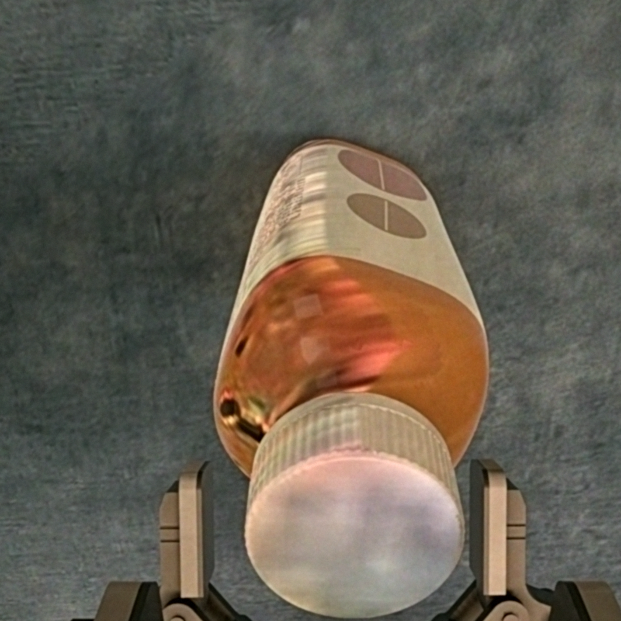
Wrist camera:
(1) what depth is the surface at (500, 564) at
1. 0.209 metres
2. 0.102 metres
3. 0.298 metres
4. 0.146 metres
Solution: 1
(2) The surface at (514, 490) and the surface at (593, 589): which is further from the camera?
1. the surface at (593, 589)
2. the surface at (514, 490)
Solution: 2
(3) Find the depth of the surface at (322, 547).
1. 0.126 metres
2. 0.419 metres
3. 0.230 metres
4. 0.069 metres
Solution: 1
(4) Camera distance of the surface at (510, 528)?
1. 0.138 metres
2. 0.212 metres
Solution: 2
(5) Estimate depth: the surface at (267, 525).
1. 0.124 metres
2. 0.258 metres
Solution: 1
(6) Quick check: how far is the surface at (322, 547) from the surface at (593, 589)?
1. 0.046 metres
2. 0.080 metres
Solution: 1
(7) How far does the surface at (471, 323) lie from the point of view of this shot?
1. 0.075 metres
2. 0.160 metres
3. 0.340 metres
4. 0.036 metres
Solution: 2
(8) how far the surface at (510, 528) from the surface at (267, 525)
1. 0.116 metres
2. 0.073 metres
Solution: 1
